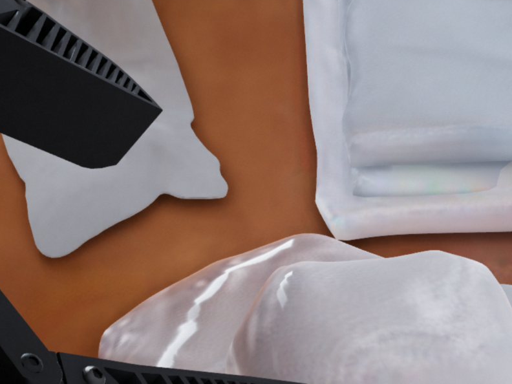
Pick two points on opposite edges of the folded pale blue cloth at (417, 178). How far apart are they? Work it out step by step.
Actual size ≈ 7.3 cm
Edge pixels: (351, 179), (498, 178)
Apparent size = √((498 - 351)² + (179 - 178)²) = 147 px
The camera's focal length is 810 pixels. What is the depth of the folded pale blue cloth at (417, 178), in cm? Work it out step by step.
Distance from the camera = focal length × actual size / apparent size = 810 × 7.3 / 147 = 40.2 cm
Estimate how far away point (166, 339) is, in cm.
30.6
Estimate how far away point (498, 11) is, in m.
0.490
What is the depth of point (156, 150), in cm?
42.8
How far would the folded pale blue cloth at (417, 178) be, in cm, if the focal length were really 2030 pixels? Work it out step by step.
Distance from the camera = focal length × actual size / apparent size = 2030 × 7.3 / 147 = 100.8 cm
